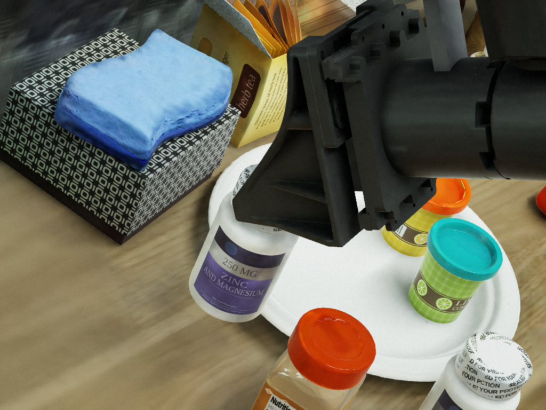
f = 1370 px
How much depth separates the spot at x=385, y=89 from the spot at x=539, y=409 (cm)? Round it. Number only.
23
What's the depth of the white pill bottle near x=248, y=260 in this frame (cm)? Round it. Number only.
73
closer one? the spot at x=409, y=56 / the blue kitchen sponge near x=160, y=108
spot at x=409, y=56
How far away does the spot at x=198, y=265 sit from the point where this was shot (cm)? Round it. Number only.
76
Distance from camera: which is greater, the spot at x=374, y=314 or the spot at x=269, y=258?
spot at x=374, y=314
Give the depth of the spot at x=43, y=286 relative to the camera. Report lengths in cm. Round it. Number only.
81
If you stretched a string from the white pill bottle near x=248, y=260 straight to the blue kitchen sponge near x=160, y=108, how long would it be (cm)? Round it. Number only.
15
